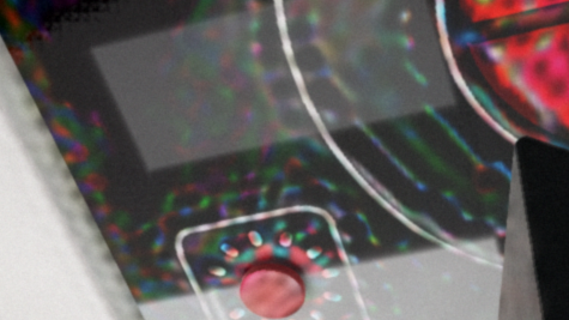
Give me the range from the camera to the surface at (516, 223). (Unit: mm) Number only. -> 79
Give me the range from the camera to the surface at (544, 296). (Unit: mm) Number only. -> 67
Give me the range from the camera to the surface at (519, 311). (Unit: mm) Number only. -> 78
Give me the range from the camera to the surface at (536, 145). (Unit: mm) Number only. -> 79
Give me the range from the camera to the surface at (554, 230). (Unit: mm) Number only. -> 72
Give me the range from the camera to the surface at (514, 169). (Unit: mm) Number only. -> 80
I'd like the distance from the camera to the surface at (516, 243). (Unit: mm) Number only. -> 79
